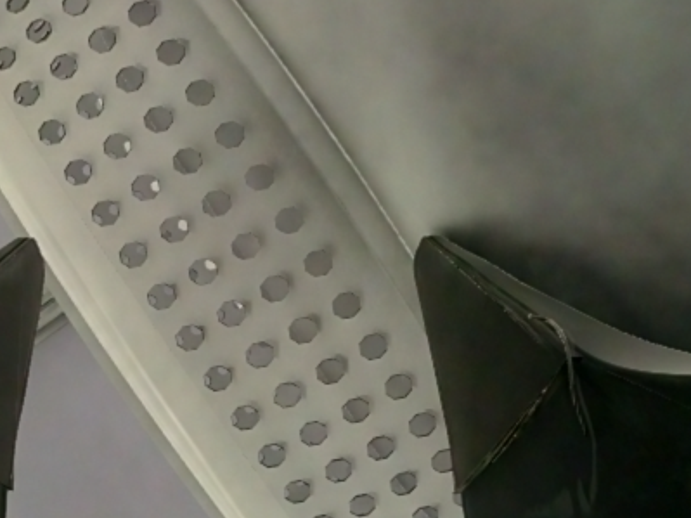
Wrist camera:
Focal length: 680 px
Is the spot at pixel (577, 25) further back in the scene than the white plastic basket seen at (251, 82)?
No.

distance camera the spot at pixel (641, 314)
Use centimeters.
It's about 10.5 centimeters away.

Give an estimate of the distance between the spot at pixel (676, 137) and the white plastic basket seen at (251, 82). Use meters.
Straight line: 0.122 meters.

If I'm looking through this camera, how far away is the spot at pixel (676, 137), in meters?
About 0.078 meters.

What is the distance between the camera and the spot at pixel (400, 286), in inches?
It's roughly 6.8 inches from the lens.

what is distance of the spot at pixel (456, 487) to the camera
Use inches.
About 5.2 inches from the camera.

